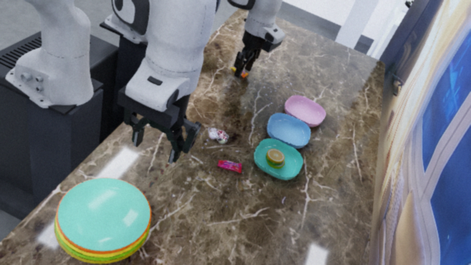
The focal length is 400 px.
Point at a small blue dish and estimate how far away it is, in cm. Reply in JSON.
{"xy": [301, 135], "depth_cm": 123.5}
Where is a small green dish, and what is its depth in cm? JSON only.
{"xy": [296, 164], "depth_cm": 112.8}
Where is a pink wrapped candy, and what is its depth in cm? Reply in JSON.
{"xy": [223, 164], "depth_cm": 103.9}
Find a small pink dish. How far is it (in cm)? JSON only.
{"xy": [308, 109], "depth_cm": 135.6}
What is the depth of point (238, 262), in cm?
85.1
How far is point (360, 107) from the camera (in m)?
1.46
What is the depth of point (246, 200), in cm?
98.5
